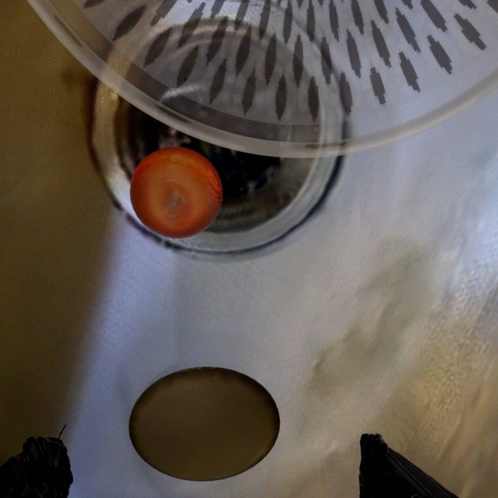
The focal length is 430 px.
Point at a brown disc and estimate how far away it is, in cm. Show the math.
Location: (184, 438)
Edges: (128, 424), (280, 424)
Size in pixels = 280 - 128 = 152 px
Physical size ~ 8.0 cm
Depth = focal length * physical size / size in pixels = 430 * 8.0 / 152 = 22.6 cm
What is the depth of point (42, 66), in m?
0.182
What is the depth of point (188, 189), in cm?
17.2
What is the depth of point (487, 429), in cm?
20.3
